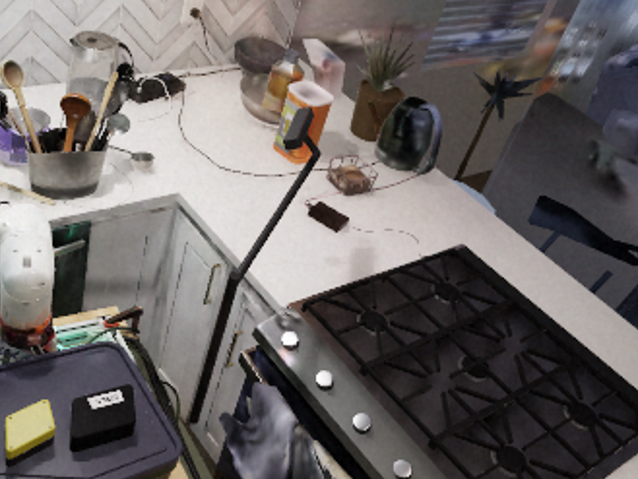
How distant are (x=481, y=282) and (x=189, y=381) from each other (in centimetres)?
96.7

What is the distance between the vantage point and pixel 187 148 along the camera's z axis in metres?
2.424

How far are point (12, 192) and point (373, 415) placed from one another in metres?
1.104

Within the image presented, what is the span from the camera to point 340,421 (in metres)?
1.761

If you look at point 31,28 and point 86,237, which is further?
point 31,28

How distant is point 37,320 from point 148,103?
1088 millimetres

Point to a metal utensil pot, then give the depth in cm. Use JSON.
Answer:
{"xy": [49, 171], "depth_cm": 198.9}

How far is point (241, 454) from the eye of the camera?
2.003 m

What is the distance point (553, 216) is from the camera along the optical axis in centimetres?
275.1

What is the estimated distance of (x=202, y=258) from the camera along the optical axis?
2.249 metres

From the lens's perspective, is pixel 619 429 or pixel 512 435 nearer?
pixel 512 435

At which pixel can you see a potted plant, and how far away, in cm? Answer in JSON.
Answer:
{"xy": [388, 95], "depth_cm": 271.9}

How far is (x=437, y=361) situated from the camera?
1930 millimetres

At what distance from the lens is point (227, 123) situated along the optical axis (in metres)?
2.608

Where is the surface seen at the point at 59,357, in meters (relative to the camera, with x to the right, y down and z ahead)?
(-0.560, 0.254, 1.635)

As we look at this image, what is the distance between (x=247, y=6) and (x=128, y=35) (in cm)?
47.0

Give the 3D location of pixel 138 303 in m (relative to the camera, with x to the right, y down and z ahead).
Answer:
(-0.577, 0.204, 2.455)

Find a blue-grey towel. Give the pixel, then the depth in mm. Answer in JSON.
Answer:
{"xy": [272, 478], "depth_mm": 1929}

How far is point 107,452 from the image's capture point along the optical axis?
147.6 cm

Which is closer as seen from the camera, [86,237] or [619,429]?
[619,429]
